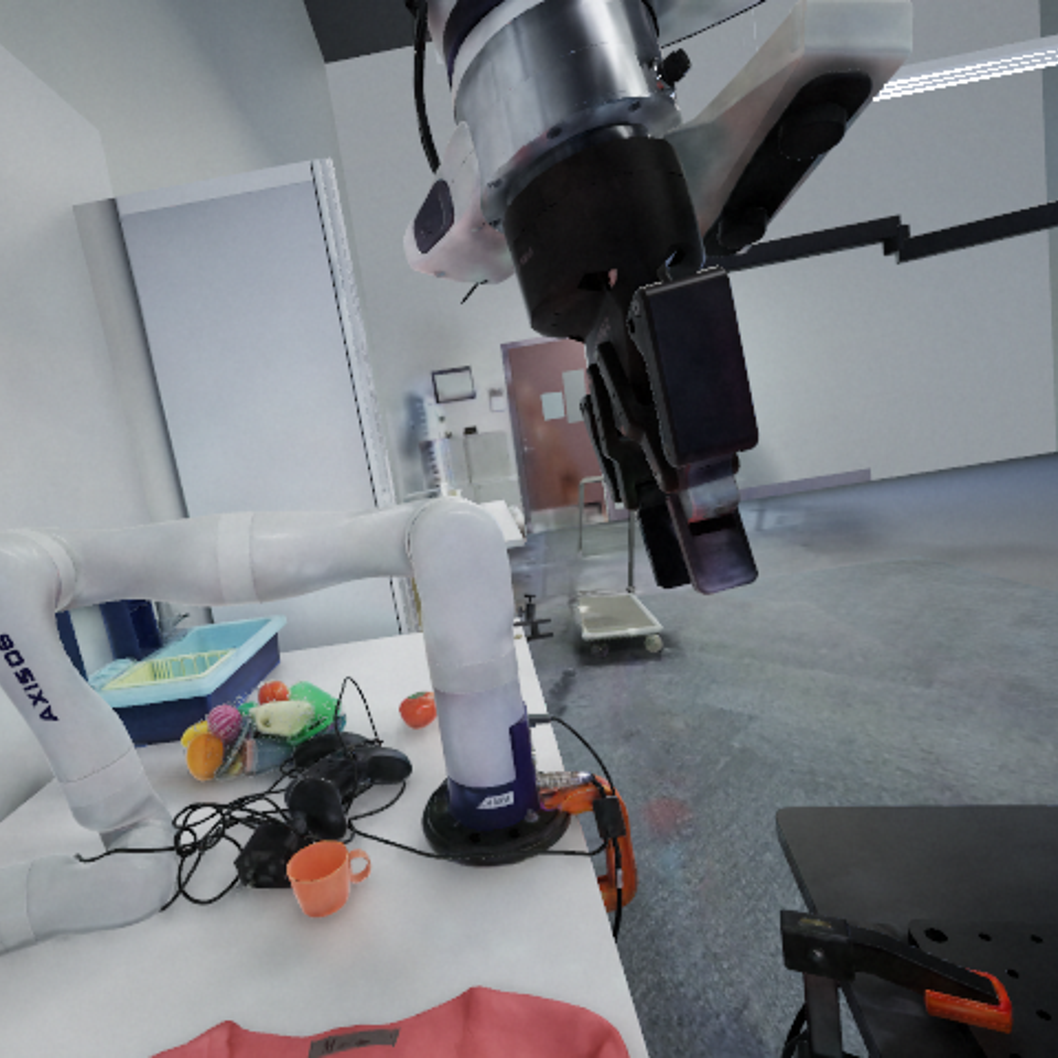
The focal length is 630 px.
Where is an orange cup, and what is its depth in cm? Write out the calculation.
Position in the image: (320, 867)
Opposite edges: (318, 842), (343, 905)
Size in the image = sqrt((343 - 318)^2 + (905 - 842)^2) = 68 px
True size ≈ 6.2 cm
Distance from the camera = focal length * true size / size in the image = 630 * 6.2 / 68 = 57.4 cm
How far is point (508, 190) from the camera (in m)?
0.266
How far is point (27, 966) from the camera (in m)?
0.575
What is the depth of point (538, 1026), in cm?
42.9
